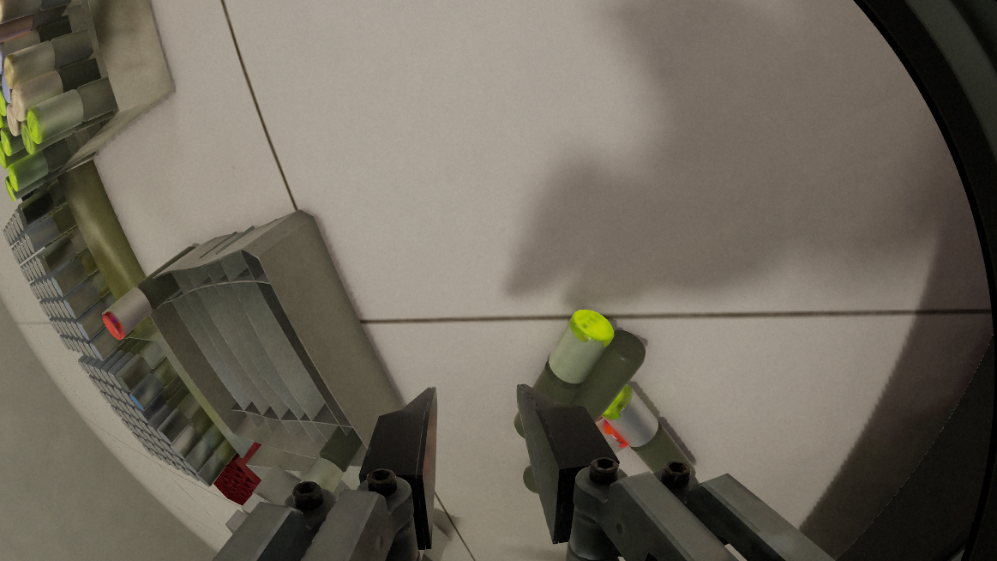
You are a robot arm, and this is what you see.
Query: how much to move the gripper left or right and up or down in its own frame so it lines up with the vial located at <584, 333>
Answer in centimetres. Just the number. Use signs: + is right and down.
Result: (+4.4, -1.2)
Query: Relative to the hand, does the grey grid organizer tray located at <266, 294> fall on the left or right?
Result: left
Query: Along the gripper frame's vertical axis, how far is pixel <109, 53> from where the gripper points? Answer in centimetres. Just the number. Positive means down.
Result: -15.3
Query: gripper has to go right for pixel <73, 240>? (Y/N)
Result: N
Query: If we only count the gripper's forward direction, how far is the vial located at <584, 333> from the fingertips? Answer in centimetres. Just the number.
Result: 3.0
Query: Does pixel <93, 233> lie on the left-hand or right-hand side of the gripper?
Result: left
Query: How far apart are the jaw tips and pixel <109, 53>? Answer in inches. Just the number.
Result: 9.4
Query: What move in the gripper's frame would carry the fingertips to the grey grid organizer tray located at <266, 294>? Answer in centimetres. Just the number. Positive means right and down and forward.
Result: (-10.1, -2.1, +6.9)
